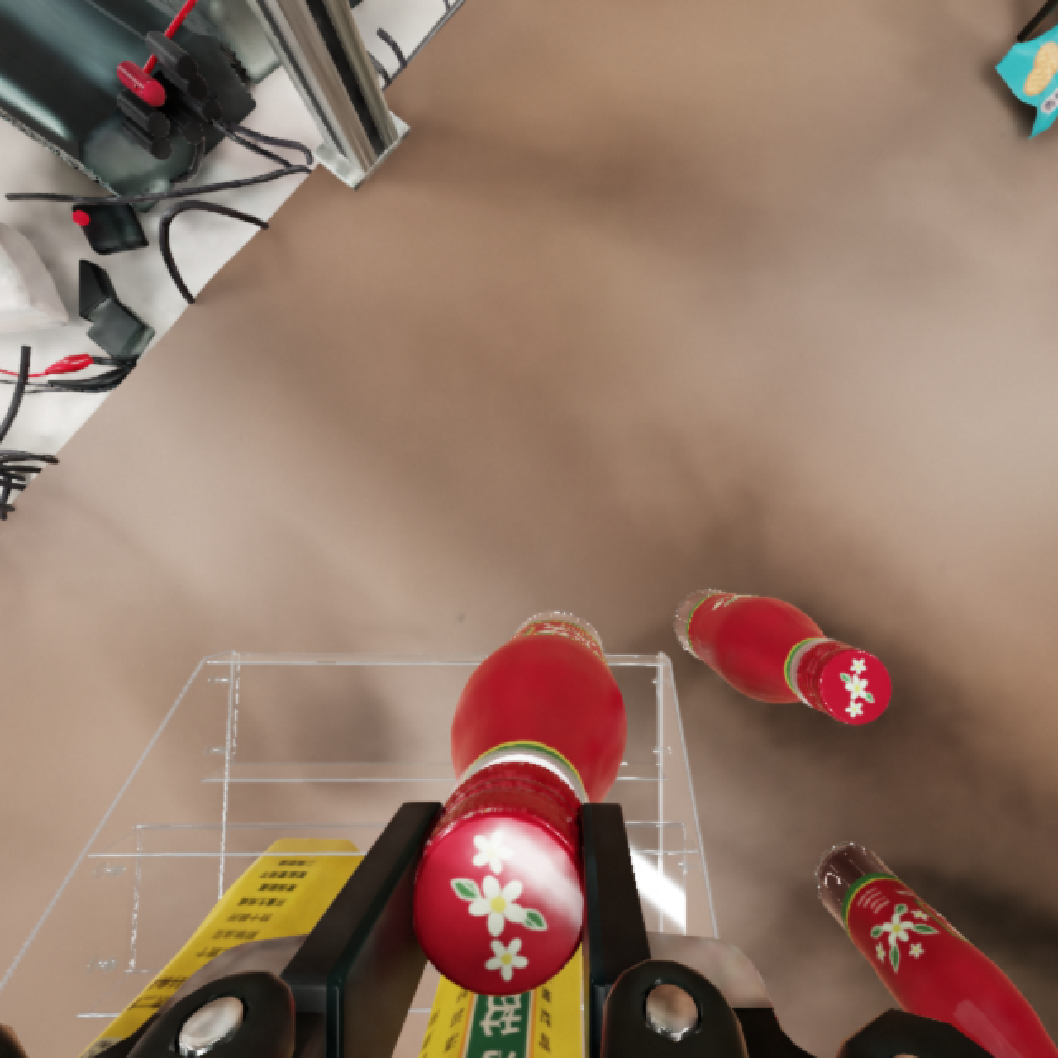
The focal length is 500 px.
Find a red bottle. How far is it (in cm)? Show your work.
Location: (910, 961)
Endpoints: (898, 1003), (961, 935)
Size in pixels = √((961 − 898)² + (1003 − 935)²) = 93 px
True size ≈ 4.9 cm
Depth = focal length × true size / size in pixels = 500 × 4.9 / 93 = 26.3 cm
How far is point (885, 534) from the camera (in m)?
0.369
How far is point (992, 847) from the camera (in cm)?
35.7
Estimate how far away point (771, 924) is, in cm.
34.9
